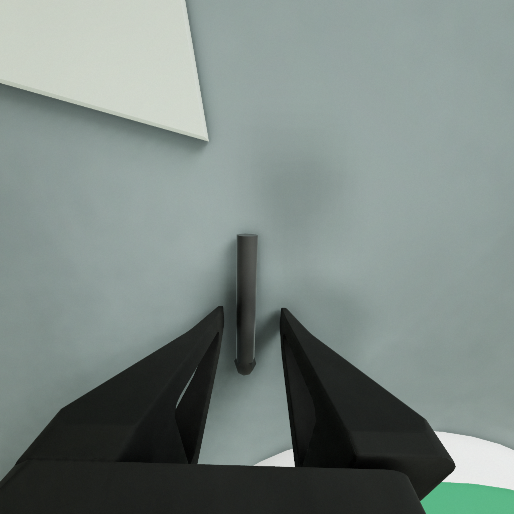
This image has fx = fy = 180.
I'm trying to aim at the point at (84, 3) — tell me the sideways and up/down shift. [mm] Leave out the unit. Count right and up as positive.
-65, 140
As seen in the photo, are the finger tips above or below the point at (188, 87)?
Below.
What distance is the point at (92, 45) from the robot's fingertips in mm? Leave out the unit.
144
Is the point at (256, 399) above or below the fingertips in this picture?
Below.
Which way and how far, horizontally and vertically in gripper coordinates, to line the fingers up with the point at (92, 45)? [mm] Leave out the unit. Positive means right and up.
-65, 127
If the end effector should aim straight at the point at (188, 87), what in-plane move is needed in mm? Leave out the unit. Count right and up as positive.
-26, 113
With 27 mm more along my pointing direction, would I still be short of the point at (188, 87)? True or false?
False.
